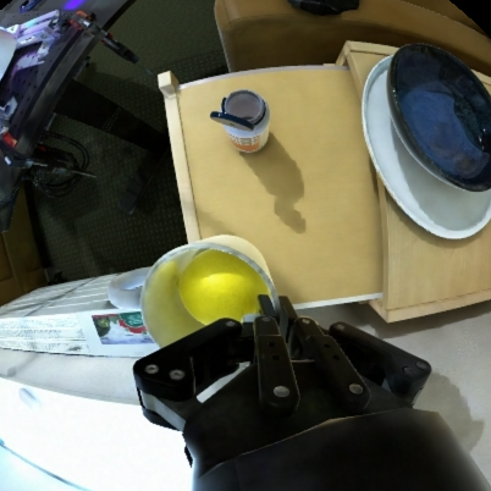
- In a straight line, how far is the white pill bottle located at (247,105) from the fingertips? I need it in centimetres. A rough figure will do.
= 23
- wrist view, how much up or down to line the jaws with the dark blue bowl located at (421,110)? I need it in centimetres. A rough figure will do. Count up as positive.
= 22
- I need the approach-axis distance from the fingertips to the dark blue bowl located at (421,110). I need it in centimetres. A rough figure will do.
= 10
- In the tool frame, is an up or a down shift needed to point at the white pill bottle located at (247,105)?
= up
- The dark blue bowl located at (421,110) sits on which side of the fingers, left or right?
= right
